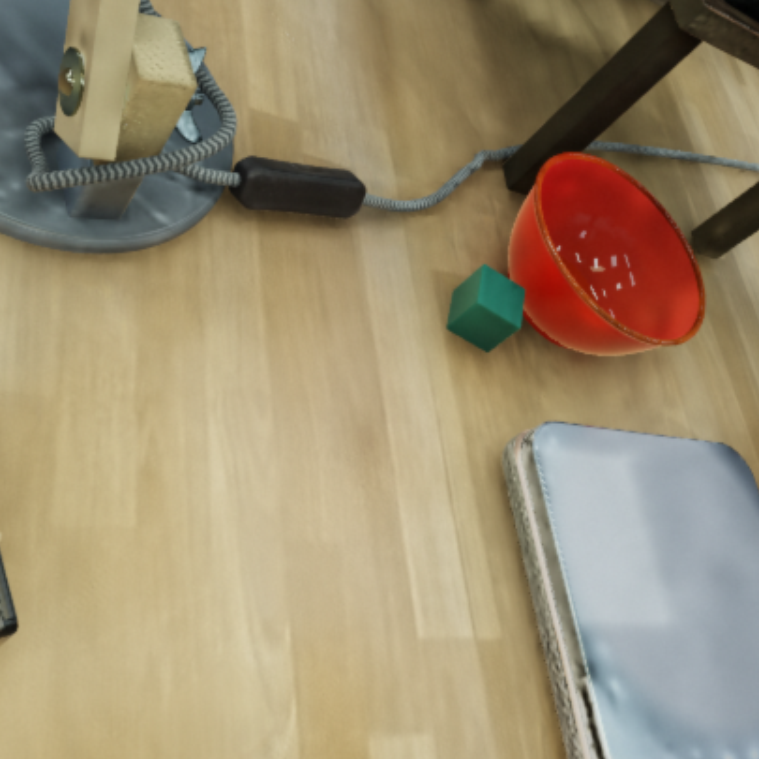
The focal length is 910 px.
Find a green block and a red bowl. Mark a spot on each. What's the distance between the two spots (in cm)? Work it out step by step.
Green block: at (501, 298), depth ≈ 41.7 cm
Red bowl: at (570, 231), depth ≈ 49.7 cm
Gap across the image ≈ 6.5 cm
Depth gap = 49.7 - 41.7 = 8.0 cm
Straight-line distance = sqrt(gap across the image^2 + depth gap^2) = sqrt(6.5^2 + 8.0^2) = 10.3 cm
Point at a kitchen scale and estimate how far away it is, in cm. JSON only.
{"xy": [684, 546], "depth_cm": 40.4}
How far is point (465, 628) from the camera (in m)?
0.353
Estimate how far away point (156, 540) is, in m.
0.303
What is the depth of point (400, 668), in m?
0.329
